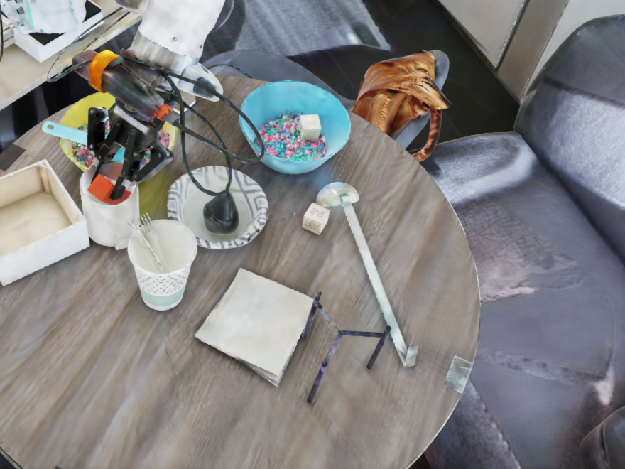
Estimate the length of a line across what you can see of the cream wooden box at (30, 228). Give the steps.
Actual span ≈ 14.5 cm
Endpoints: (5, 174), (47, 265)
Span in pixels = √((47 - 5)² + (265 - 174)²) = 100 px
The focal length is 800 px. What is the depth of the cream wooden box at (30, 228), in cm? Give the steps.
Depth = focal length · actual span / span in pixels = 800 · 14.5 / 100 = 116.0 cm
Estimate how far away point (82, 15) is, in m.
1.810
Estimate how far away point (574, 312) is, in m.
1.936
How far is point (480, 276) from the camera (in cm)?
197.7
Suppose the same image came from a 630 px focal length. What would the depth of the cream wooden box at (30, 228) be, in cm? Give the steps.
Depth = focal length · actual span / span in pixels = 630 · 14.5 / 100 = 91.3 cm
